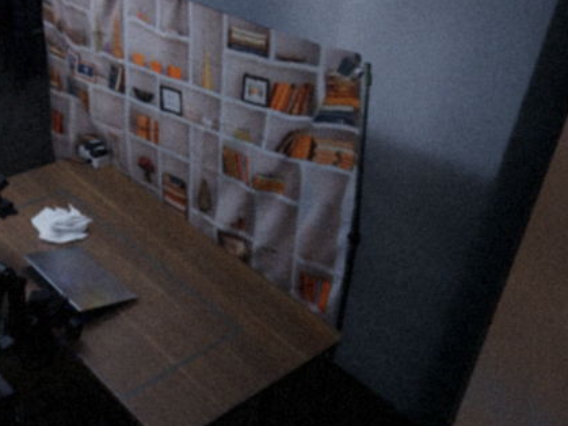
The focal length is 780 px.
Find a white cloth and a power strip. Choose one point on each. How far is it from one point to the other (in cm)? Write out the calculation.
White cloth: pixel (49, 225), depth ≈ 290.4 cm
Power strip: pixel (92, 149), depth ≈ 332.0 cm
Offset in the image plane ≈ 32.5 cm
Depth offset = 332.0 − 290.4 = 41.6 cm
Distance = √(offset in the image plane² + depth offset²) = √(32.5² + 41.6²) = 52.8 cm
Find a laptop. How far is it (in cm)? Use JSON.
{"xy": [82, 277], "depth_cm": 263.8}
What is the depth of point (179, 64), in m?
2.764
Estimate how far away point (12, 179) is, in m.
3.205
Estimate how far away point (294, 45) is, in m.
2.366
